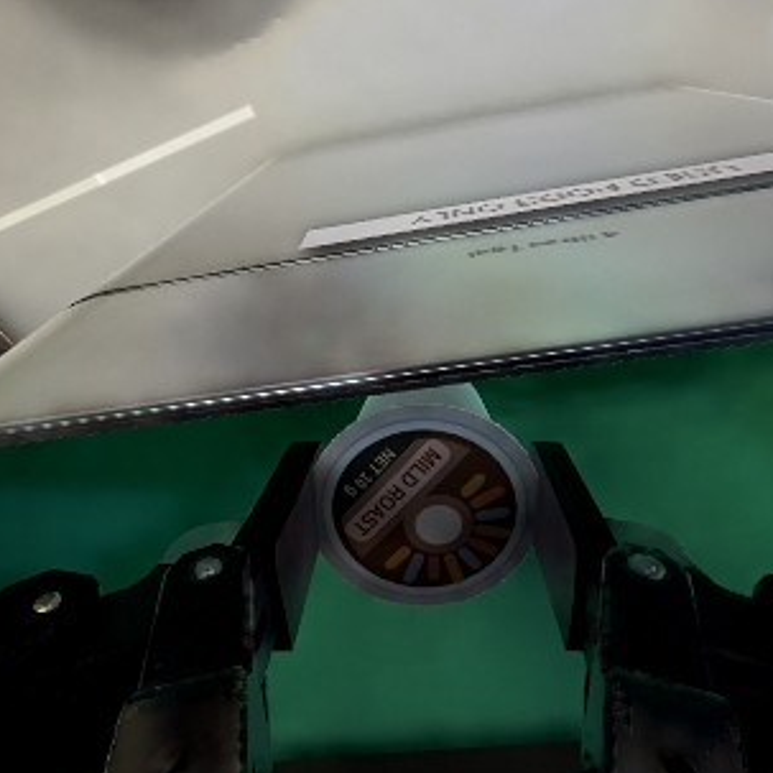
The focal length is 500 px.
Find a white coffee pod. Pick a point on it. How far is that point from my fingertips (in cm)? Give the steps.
Where the fingertips would meet: pixel (424, 475), depth ~ 12.0 cm
White coffee pod: pixel (399, 519), depth ~ 10.8 cm
Ahead = object depth - fingertip depth = 10.8 - 12.0 = -1.2 cm
Right of the fingertips ~ -0.5 cm
Down from the fingertips ~ 0.7 cm
Straight-line distance = sqrt(ahead**2 + right**2 + down**2) = sqrt((-1.2)**2 + (-0.5)**2 + 0.7**2) = 1.5 cm
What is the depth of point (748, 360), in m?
0.221
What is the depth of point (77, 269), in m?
0.282
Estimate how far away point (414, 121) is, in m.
0.241
